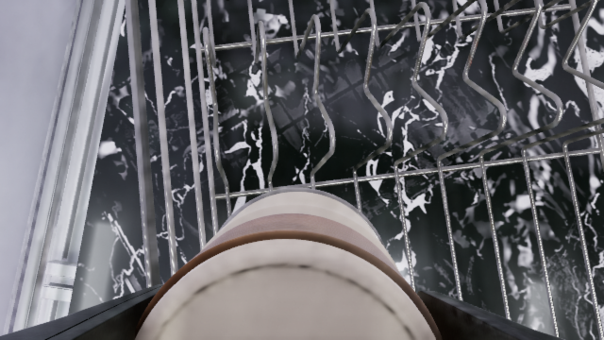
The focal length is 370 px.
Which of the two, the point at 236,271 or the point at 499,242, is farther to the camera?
the point at 499,242

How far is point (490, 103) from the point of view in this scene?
0.296 m

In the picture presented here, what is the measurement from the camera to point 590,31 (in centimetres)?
30.2

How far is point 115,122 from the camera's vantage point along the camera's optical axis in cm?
29.5

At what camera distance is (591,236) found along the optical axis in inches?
11.23

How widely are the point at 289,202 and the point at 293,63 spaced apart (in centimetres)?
20.6

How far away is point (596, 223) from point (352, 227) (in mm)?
279

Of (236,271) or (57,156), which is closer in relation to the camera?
(236,271)

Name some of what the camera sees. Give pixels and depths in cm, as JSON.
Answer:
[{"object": "silver wire dish rack", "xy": [210, 49], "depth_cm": 23.1}]

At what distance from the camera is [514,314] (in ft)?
0.917

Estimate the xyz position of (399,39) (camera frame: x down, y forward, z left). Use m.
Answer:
(-0.107, 0.302, -0.080)

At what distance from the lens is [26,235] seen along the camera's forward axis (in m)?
0.320

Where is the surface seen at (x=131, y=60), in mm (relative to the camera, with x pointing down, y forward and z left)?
(-53, 178, 82)

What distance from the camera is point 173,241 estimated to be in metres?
0.202

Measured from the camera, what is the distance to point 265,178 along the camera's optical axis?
0.290 meters

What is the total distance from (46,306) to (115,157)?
0.484 ft

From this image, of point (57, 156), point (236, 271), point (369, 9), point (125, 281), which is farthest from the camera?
point (57, 156)

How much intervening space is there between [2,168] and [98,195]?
7.8cm
